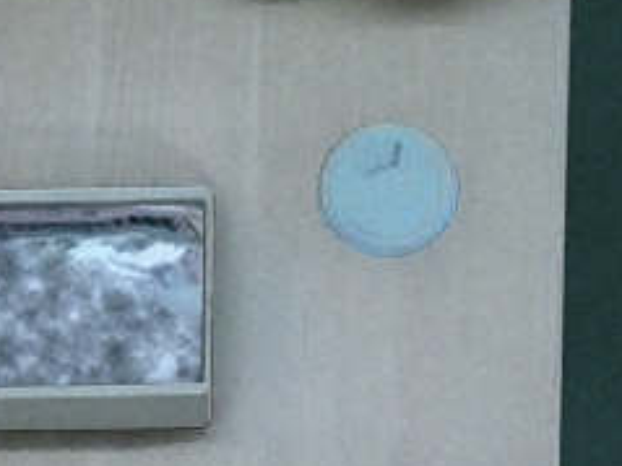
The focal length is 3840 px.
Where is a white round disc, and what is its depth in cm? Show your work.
Pixel: (407, 183)
Edges: (325, 158), (450, 220)
Apparent size = √((450 - 325)² + (220 - 158)²) = 140 px
Physical size ≈ 7.5 cm
Depth = focal length × physical size / apparent size = 3840 × 7.5 / 140 = 205.7 cm
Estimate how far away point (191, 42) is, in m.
2.060
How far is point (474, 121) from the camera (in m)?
2.033
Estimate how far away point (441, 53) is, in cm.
204.4
